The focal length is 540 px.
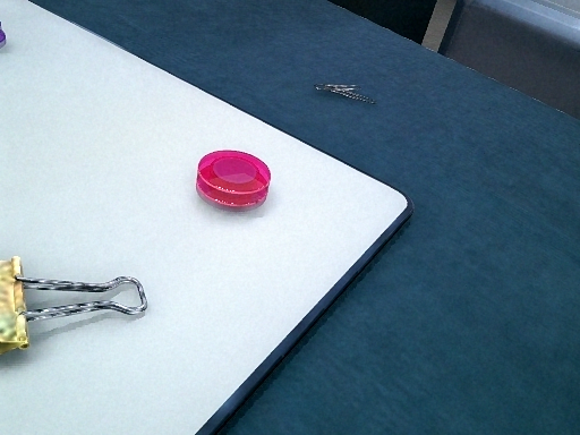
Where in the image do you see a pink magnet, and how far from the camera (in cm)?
[232,168], 22.0 cm

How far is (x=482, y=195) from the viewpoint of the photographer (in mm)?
284

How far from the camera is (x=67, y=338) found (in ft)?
0.52

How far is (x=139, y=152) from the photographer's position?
24.2cm

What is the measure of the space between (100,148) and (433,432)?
0.18m

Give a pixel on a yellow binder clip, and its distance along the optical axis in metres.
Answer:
(13, 313), 0.151 metres

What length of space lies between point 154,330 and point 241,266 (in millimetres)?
42

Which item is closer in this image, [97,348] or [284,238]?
[97,348]

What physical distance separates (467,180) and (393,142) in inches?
1.85

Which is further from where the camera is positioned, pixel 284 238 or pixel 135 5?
pixel 135 5

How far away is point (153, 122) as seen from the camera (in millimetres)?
264

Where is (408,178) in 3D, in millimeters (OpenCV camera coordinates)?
(62, -21, 282)

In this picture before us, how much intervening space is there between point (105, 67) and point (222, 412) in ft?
0.72

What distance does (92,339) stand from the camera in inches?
6.32

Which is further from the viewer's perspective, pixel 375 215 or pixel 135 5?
pixel 135 5

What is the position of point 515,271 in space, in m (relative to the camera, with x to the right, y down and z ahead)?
(0.100, 0.024, 0.238)

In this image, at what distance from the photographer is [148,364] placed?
158 millimetres

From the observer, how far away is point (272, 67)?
0.36 metres

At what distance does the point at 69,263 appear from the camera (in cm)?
18.2
